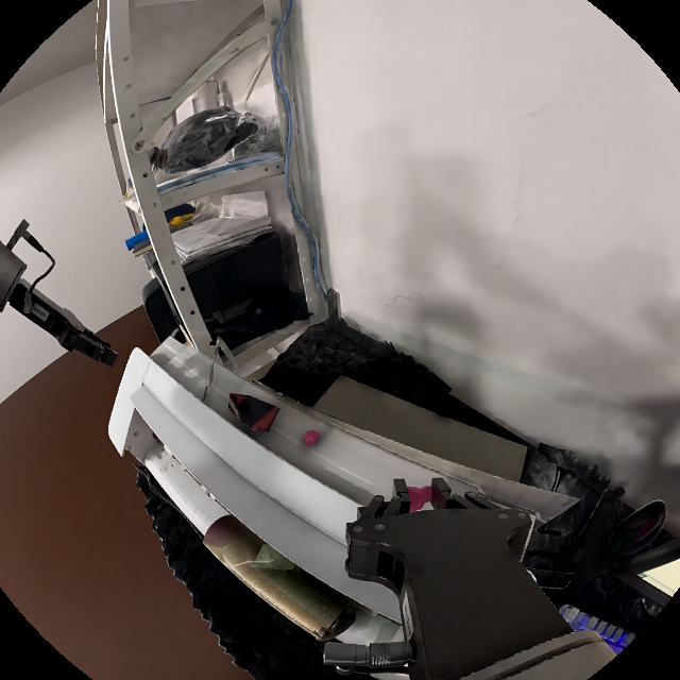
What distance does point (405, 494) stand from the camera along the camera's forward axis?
149 millimetres

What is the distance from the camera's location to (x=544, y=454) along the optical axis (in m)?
0.35

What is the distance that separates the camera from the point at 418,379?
501 mm

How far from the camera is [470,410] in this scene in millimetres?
436

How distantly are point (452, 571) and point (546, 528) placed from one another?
1.145 ft

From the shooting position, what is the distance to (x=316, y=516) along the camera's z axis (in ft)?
0.65

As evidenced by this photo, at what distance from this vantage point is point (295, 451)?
0.25m

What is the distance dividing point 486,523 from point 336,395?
0.40 metres

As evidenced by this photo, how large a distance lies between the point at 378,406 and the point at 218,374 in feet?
0.85

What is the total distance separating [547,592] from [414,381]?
40.6 centimetres

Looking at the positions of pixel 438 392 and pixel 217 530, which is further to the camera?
pixel 438 392

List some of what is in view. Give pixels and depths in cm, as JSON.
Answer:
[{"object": "dark plastic bag", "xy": [217, 134], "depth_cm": 37.3}, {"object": "flat rectangular board", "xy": [355, 414], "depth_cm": 45.8}, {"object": "dark red scrap", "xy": [256, 411], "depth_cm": 27.5}]

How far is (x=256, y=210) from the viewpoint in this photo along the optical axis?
2.282 ft

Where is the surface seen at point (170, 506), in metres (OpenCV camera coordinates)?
(-0.256, 0.251, 0.335)

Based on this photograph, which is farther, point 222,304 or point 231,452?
point 222,304

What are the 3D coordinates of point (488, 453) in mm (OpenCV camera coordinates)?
(222, 170, 373)

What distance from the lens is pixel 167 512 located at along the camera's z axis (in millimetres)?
328

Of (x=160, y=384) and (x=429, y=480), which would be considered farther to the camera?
(x=160, y=384)
